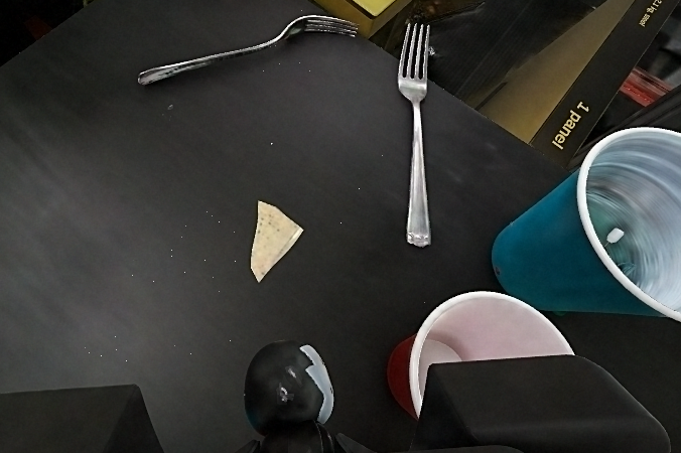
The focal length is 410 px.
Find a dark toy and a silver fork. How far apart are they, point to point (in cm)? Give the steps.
Dark toy: at (293, 406), depth ≈ 13.0 cm
Silver fork: at (415, 223), depth ≈ 30.4 cm
Difference across the image ≈ 9.5 cm
Depth difference = 30.4 - 13.0 = 17.4 cm
Total distance = √(difference across the image² + depth difference²) = √(9.5² + 17.4²) = 19.8 cm
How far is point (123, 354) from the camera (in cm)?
26.0
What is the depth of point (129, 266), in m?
0.281
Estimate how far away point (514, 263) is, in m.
0.265
